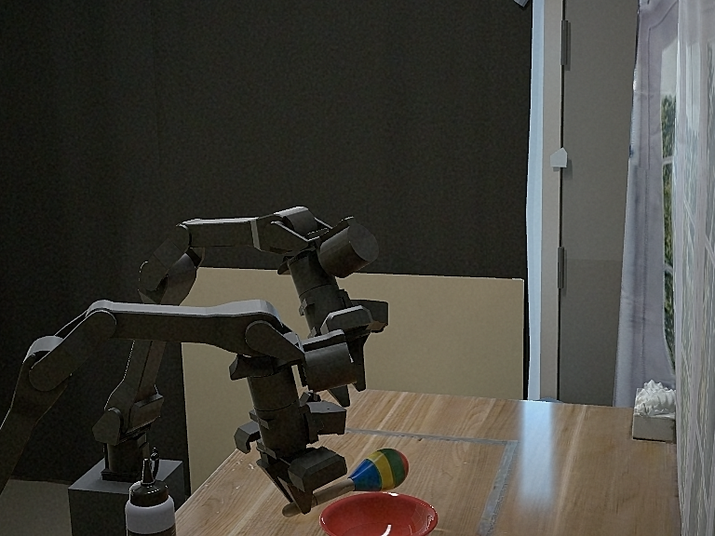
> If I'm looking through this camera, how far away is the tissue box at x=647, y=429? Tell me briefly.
The tissue box at x=647, y=429 sits 1.95 m from the camera.
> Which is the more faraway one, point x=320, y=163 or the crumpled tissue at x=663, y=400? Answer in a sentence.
Comparing point x=320, y=163 with the crumpled tissue at x=663, y=400, the object at greater depth is point x=320, y=163.
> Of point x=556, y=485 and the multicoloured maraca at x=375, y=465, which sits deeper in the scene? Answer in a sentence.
Between point x=556, y=485 and the multicoloured maraca at x=375, y=465, the more distant from the lens is point x=556, y=485.
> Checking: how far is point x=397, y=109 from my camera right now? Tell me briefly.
Along the camera's viewing axis, point x=397, y=109 is 3.27 m out.
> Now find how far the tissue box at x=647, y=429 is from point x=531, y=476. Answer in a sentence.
The estimated distance from the tissue box at x=647, y=429 to point x=531, y=476 is 0.26 m.
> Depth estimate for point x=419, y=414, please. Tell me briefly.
The image puts point x=419, y=414 at a depth of 2.10 m.
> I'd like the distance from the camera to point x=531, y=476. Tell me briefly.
The camera's distance to point x=531, y=476 comes out to 1.82 m.
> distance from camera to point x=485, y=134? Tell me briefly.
From the lens, point x=485, y=134 is about 3.22 m away.
